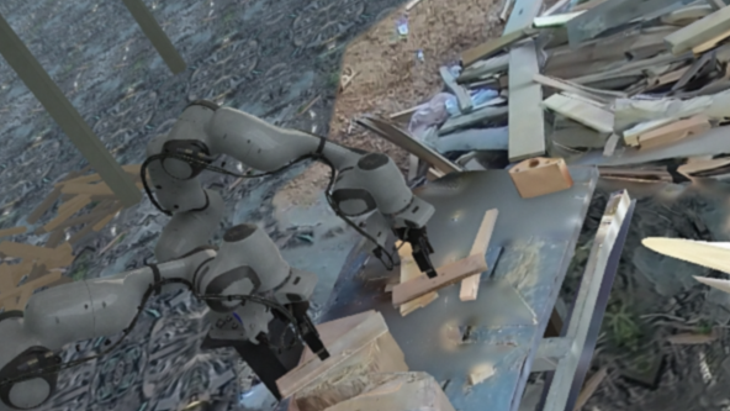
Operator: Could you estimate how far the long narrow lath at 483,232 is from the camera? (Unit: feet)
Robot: The distance between the lens and the long narrow lath at 483,232 is 7.7 ft.
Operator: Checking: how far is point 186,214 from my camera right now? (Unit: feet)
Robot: The distance between the lens and point 186,214 is 7.8 ft.
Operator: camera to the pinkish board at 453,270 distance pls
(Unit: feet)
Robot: The distance between the lens and the pinkish board at 453,270 is 7.5 ft.
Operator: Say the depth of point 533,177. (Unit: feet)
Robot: As far as I can tell, point 533,177 is 7.7 ft from the camera.
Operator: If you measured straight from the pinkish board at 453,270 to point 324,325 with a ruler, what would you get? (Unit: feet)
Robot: The vector from the pinkish board at 453,270 to point 324,325 has a length of 1.2 ft.
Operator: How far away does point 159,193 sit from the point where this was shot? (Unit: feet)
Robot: Point 159,193 is at a depth of 7.4 ft.
